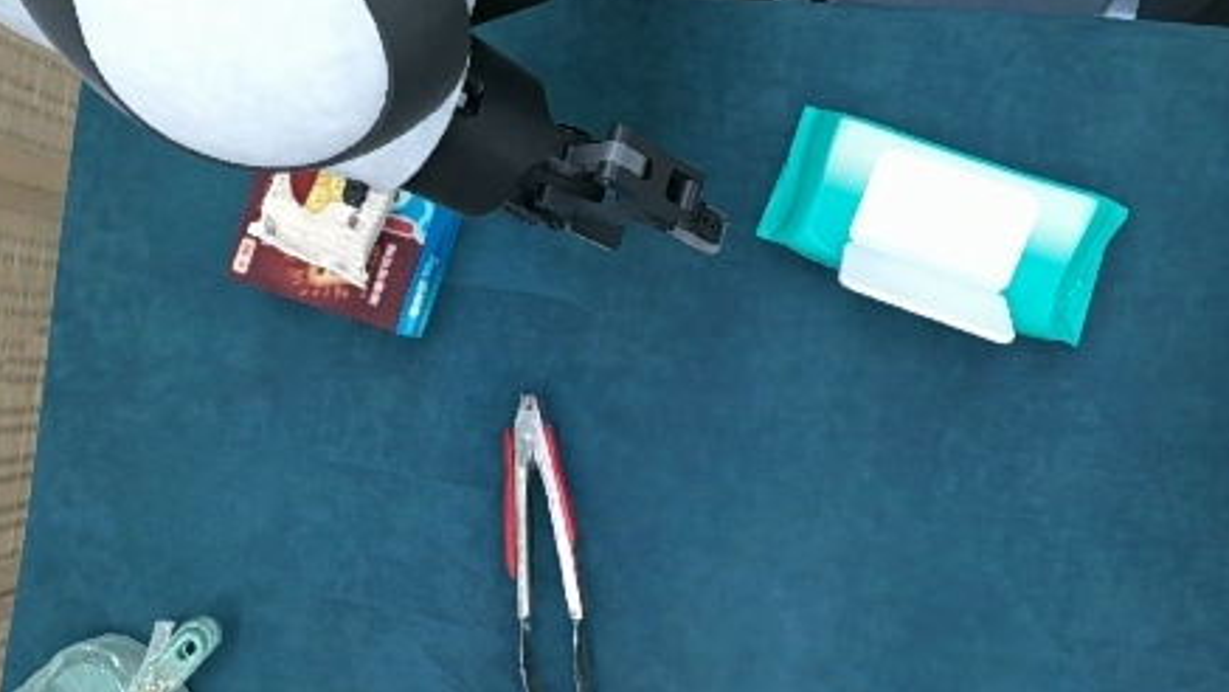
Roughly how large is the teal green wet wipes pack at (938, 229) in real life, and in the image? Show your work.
Actual size ≈ 20.4 cm
Edges: (781, 172), (1093, 285)
Size in the image = √((1093 - 781)² + (285 - 172)²) = 332 px
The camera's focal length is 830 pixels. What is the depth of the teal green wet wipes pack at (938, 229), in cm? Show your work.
Distance = focal length · actual size / size in the image = 830 · 20.4 / 332 = 51.0 cm
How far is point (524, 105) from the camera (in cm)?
35.7
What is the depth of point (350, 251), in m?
0.548
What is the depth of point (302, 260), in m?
0.574
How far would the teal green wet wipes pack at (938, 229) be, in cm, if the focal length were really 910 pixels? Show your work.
Distance = focal length · actual size / size in the image = 910 · 20.4 / 332 = 55.9 cm
